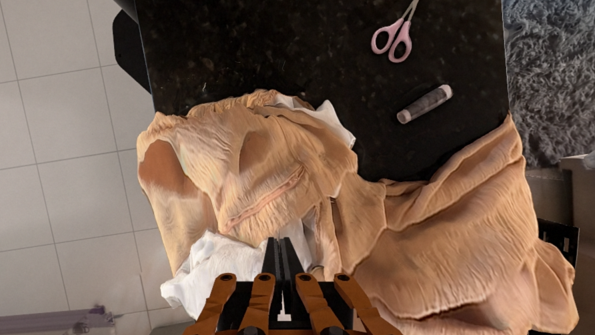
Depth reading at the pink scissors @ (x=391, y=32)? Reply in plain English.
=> About 284mm.
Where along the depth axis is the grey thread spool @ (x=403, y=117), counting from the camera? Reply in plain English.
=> Estimated at 283mm.
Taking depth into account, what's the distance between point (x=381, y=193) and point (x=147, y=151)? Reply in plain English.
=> ~234mm
